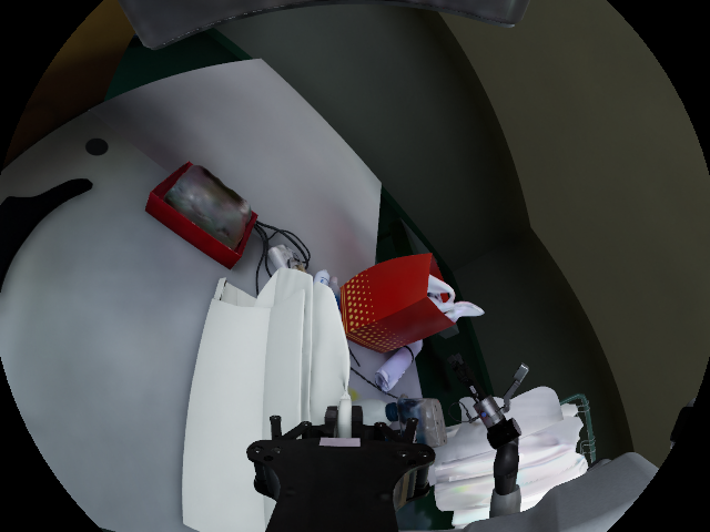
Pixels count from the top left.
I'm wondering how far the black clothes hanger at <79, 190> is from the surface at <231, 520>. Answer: 51.1cm.
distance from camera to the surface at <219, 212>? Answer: 41.5cm.
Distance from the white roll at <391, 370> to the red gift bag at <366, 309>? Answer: 20.7cm.
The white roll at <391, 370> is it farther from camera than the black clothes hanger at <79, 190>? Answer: Yep.
